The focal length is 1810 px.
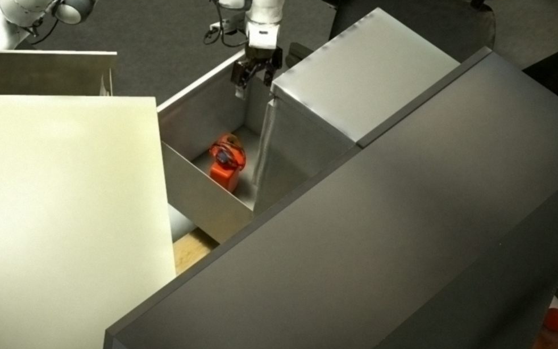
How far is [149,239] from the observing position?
3.500 m

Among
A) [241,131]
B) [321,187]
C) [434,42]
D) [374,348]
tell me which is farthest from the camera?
[434,42]

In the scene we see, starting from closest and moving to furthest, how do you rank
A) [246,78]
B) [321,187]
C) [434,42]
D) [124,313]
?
[321,187], [124,313], [246,78], [434,42]

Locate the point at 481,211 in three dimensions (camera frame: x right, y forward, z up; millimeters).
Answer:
(343, 3066, -62)

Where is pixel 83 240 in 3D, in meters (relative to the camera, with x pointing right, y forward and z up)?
(-0.374, 3.473, -0.126)

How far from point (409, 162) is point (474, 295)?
254 millimetres

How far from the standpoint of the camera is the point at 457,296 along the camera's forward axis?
3.033 m

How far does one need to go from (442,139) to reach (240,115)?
5.197ft

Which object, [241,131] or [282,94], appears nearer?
[282,94]

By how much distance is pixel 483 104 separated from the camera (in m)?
3.242

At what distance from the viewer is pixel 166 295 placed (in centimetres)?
284.7

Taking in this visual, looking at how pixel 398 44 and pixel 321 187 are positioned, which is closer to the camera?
pixel 321 187

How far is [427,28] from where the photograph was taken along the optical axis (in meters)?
5.857

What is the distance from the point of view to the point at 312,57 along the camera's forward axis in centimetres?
404.7

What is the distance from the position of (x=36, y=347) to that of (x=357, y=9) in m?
2.816

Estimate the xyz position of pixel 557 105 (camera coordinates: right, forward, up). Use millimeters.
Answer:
(503, 3269, 125)

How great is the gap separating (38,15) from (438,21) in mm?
1797

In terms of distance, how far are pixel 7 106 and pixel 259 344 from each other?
3.582 feet

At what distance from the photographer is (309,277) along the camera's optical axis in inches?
114.71

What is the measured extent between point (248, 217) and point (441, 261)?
139.1 cm

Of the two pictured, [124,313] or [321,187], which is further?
[124,313]

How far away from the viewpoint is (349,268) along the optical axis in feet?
9.643

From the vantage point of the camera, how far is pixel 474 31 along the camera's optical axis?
19.293 feet
